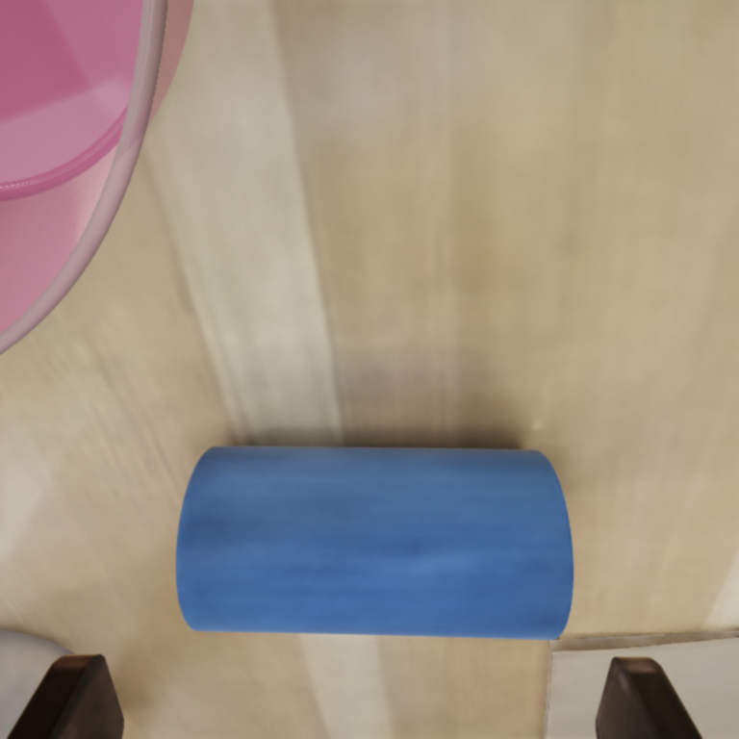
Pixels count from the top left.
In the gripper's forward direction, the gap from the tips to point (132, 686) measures 59 millimetres.
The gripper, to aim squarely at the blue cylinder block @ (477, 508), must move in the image up.
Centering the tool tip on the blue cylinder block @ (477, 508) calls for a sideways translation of 23 millimetres to the right.
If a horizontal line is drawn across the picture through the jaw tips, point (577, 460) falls above it.
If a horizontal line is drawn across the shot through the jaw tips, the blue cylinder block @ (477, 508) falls above it.
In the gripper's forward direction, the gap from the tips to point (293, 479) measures 14 millimetres.
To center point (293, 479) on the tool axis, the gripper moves 13 millimetres to the left and 25 millimetres up.
